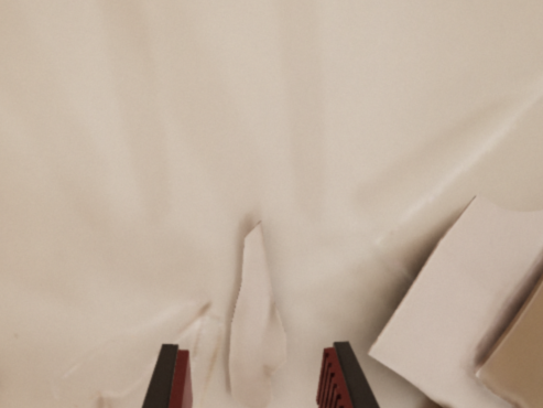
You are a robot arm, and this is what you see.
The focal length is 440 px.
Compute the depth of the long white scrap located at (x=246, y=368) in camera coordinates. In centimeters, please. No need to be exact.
Approximately 15 cm.
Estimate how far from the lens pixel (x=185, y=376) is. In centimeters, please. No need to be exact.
Approximately 11 cm.
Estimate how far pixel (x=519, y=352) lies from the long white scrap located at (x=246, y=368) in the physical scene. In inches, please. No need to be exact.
Approximately 4 in.
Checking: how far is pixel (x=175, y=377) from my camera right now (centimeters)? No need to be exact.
Approximately 10 cm.
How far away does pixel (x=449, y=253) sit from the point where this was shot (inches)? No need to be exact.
Approximately 6 in.
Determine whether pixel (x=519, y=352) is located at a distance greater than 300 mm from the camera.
No.
